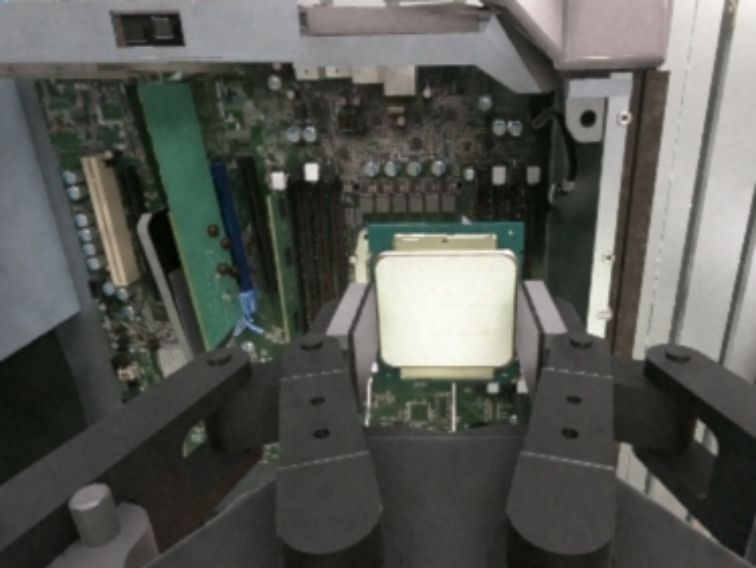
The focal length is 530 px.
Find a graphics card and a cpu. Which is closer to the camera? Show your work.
Graphics card: pixel (201, 286), depth ≈ 30.3 cm
Cpu: pixel (459, 284), depth ≈ 15.4 cm
Comparison: 15.4 < 30.3
Answer: cpu
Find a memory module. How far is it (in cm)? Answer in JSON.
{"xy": [284, 229], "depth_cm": 33.3}
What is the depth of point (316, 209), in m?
0.339
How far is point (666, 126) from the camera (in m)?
0.338
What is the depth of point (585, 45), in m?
0.165
